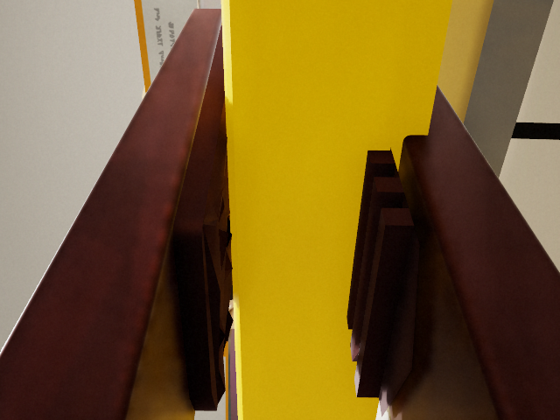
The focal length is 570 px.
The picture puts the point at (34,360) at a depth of 0.028 m.
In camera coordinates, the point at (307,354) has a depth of 0.063 m.
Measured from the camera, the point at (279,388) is 0.066 m away.
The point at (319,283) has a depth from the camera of 0.057 m.
